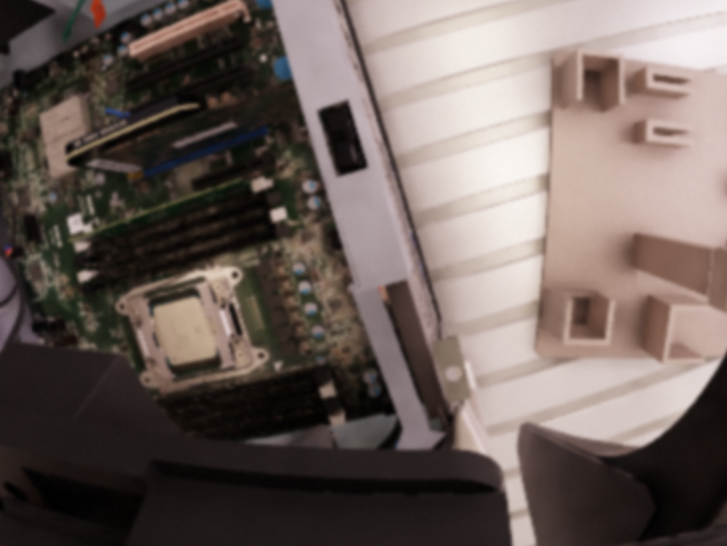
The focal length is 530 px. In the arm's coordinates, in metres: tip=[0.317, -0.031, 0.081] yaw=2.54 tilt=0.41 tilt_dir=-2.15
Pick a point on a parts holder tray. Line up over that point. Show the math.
Parts holder tray: pixel (720, 226)
Where the gripper would land: (425, 393)
Offset right in the image ≈ 0.215 m
Offset up in the image ≈ 0.048 m
Image right, in the arm's axes = (cos(yaw), sin(yaw)) = (cos(2.54), sin(2.54)) = (-0.824, 0.566)
Image up, in the arm's axes = (-sin(yaw), cos(yaw)) = (-0.566, -0.824)
Move = offset right · image right + offset up · image up = 0.215 · (-0.824, 0.566) + 0.048 · (-0.566, -0.824) = (-0.204, 0.082) m
Target = tip + move = (0.317, -0.031) + (-0.204, 0.082) = (0.113, 0.051) m
Length of the move = √((-0.204)² + 0.082²) = 0.220 m
Lined up to begin with (within 0.02 m)? 0.220 ≥ 0.02, so no
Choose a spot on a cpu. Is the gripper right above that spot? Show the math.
Cpu: pixel (176, 335)
Where the gripper would land: (425, 393)
Offset right in the image ≈ -0.166 m
Offset up in the image ≈ -0.017 m, after correcting for the viewing angle (in raw pixels, the point is above the landing spot)
Image right, in the arm's axes = (cos(yaw), sin(yaw)) = (cos(2.54), sin(2.54)) = (-0.824, 0.566)
Image up, in the arm's axes = (-sin(yaw), cos(yaw)) = (-0.566, -0.824)
Move = offset right · image right + offset up · image up = -0.166 · (-0.824, 0.566) + (-0.017) · (-0.566, -0.824) = (0.146, -0.080) m
Target = tip + move = (0.317, -0.031) + (0.146, -0.080) = (0.463, -0.111) m
Length of the move = √(0.146² + (-0.080)²) = 0.166 m
Lined up (within 0.02 m)? 0.166 ≥ 0.02, so no
